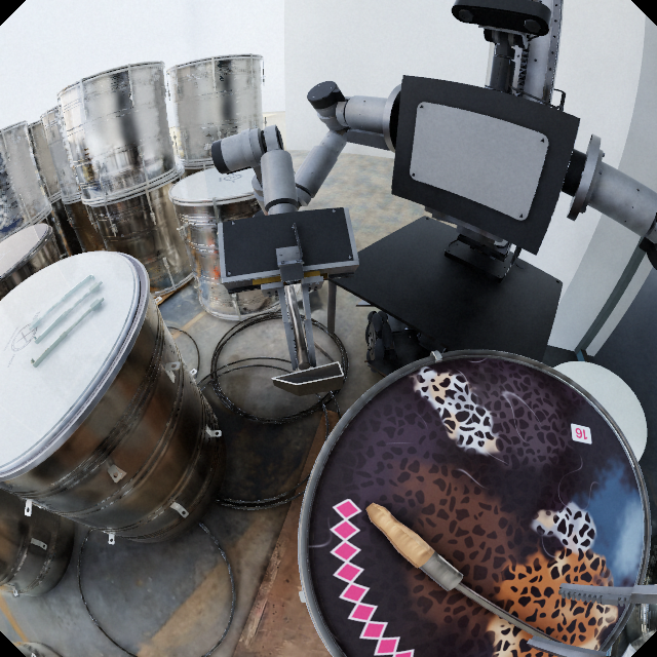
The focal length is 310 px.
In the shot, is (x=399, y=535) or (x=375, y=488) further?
(x=375, y=488)

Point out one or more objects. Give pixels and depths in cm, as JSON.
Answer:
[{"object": "file", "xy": [422, 558], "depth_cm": 18.6}, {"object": "big steel drum", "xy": [146, 461], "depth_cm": 36.9}]

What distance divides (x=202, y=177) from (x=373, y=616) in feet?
3.81

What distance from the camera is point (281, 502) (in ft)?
2.02

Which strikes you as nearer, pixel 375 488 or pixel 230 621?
pixel 375 488

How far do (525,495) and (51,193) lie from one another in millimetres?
2037

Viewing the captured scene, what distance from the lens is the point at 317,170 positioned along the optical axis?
0.62m

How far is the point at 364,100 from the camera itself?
1.657 ft

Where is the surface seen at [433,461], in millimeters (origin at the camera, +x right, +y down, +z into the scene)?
(100, 126, 262)

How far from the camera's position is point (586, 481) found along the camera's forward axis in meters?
0.22

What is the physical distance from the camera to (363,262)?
2.367 feet

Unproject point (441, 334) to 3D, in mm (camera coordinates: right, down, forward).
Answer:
(214, 11, 554)

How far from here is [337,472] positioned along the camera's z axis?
0.840 ft

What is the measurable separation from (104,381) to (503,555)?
439mm

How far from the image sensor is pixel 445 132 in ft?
1.28

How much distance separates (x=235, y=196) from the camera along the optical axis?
2.457ft

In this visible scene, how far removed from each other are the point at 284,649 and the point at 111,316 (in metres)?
0.69

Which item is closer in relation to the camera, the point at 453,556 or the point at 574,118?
the point at 453,556
